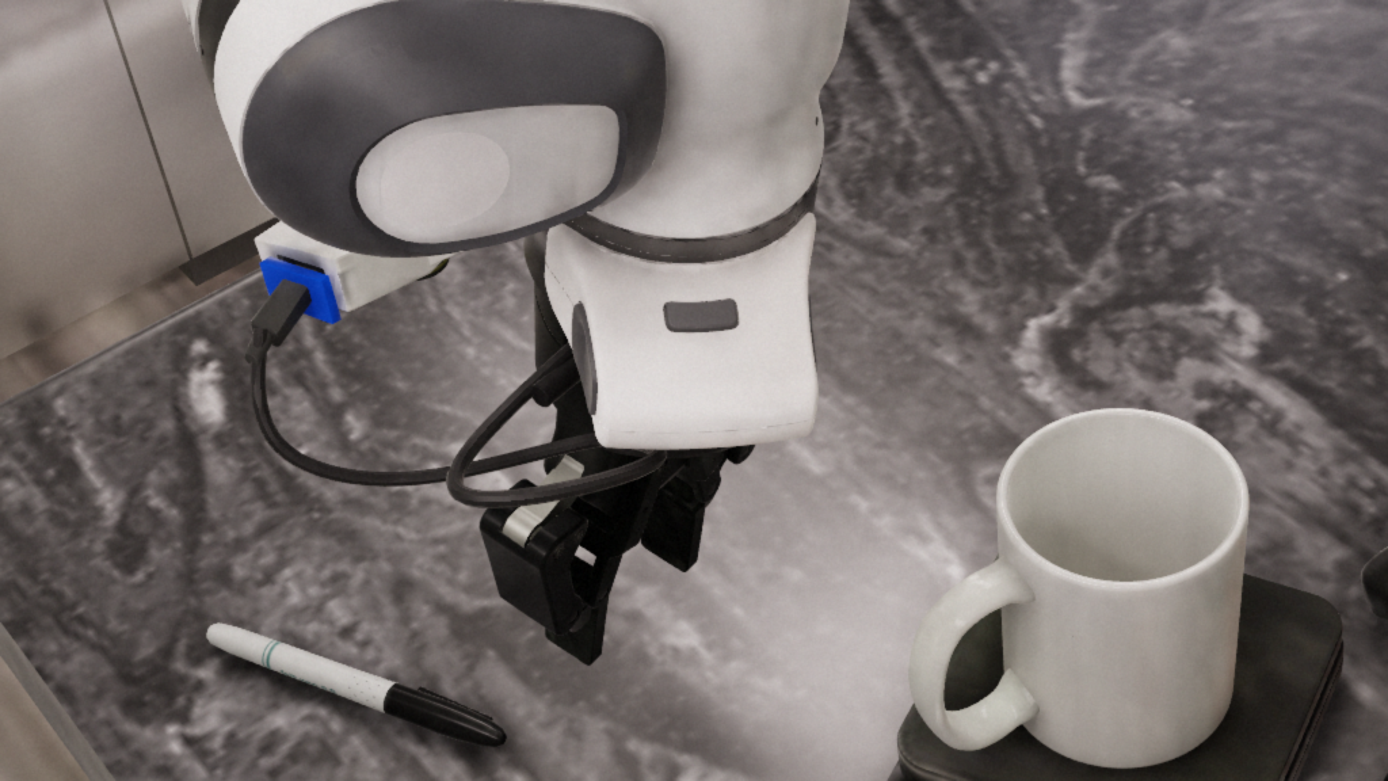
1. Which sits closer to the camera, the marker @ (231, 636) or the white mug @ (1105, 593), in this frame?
The white mug
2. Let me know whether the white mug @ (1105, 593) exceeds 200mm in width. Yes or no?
No
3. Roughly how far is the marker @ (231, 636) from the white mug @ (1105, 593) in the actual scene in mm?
359mm
